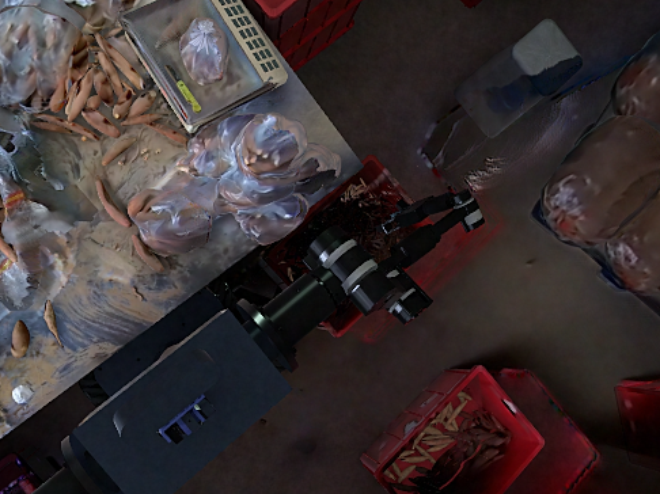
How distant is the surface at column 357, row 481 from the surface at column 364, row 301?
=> 5.1 ft
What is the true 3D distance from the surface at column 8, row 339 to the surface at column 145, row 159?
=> 1.9 ft
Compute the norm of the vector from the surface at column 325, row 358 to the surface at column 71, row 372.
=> 3.8 ft
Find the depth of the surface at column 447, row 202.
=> 5.3 ft
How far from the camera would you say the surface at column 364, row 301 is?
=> 3.6 ft
